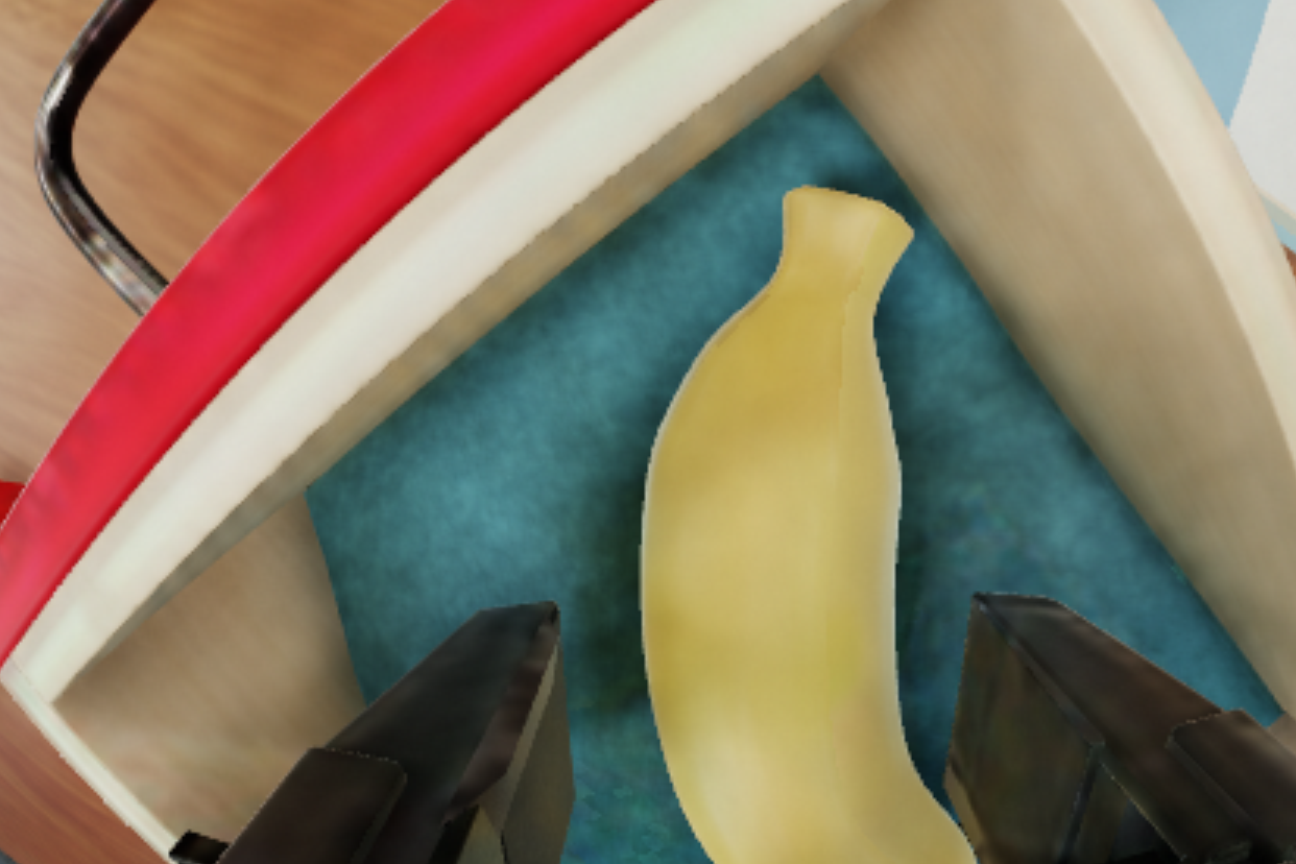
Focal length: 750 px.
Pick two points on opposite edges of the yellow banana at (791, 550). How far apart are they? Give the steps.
True size ≈ 2.9 cm
Endpoints: (641, 566), (898, 539)
Size in pixels = √((898 − 641)² + (566 − 539)²) = 258 px
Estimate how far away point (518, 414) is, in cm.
10.0
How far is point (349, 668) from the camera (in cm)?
9.0
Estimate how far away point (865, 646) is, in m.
0.075
